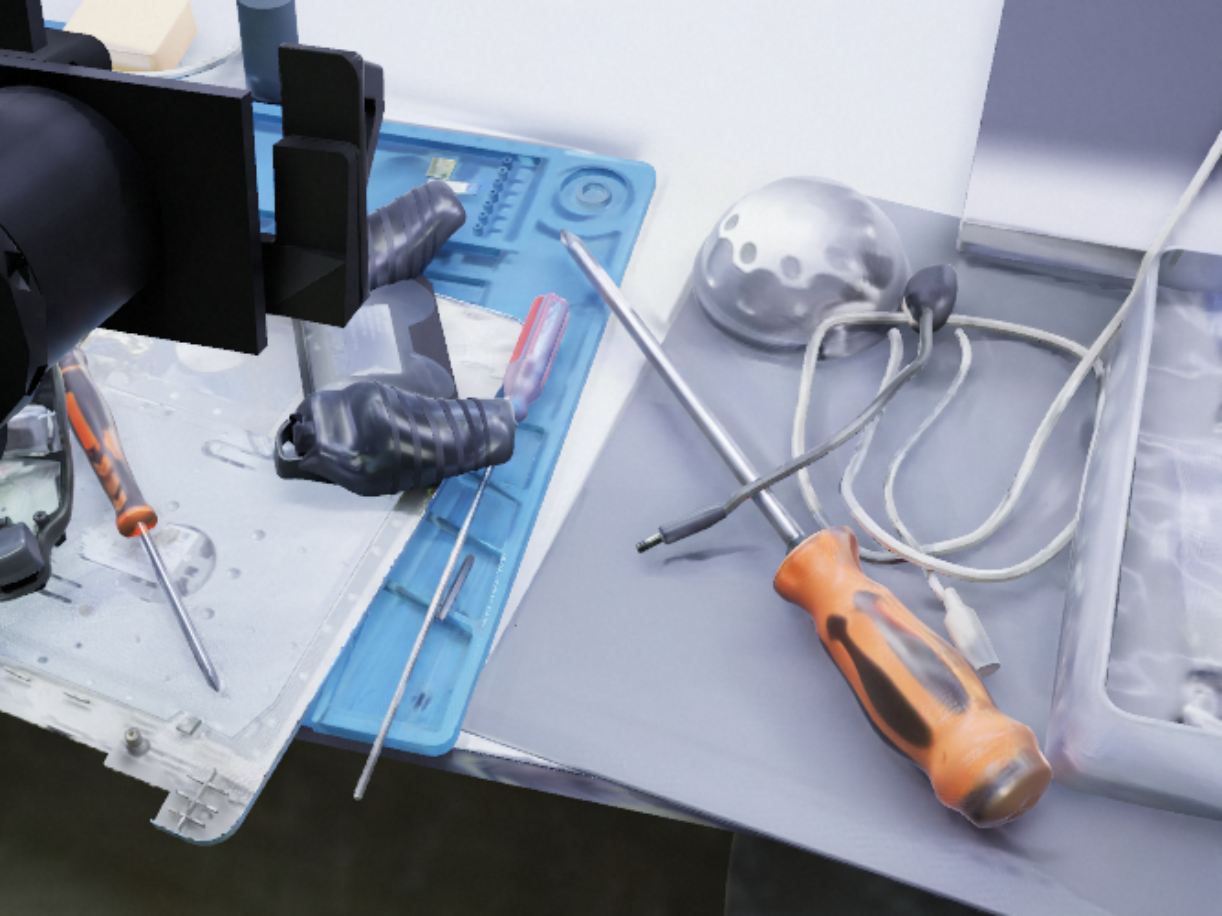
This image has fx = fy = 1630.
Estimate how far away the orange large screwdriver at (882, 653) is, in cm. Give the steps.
Actual span ≈ 11.6 cm
Edge pixels: (788, 548), (1026, 813)
Span in the image = sqrt((1026 - 788)^2 + (813 - 548)^2) = 356 px
Distance = focal length * actual span / span in the image = 1630 * 11.6 / 356 = 53.1 cm
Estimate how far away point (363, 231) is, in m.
0.409
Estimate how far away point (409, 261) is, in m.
0.650
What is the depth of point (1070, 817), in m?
0.518
